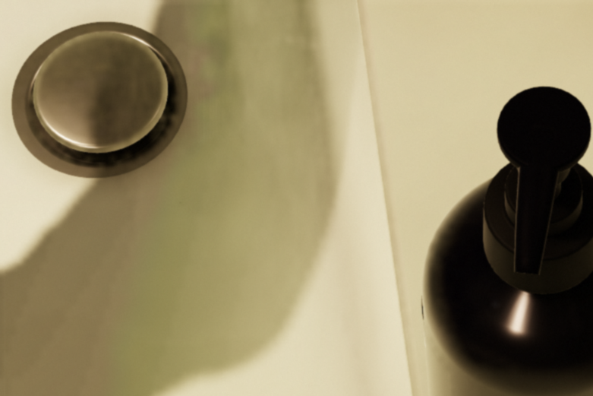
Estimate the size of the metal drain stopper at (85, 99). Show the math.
Real size: about 6.3 cm
Opposite edges: (11, 99), (187, 99)
Size in the image = 187 - 11 = 176 px
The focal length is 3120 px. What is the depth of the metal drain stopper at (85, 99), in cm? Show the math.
Distance from the camera = focal length * real size / size in the image = 3120 * 6.3 / 176 = 111.7 cm
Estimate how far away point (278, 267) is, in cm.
106.5
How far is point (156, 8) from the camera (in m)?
1.127
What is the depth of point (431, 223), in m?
0.899
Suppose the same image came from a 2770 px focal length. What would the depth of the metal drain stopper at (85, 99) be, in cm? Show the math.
Distance from the camera = focal length * real size / size in the image = 2770 * 6.3 / 176 = 99.2 cm
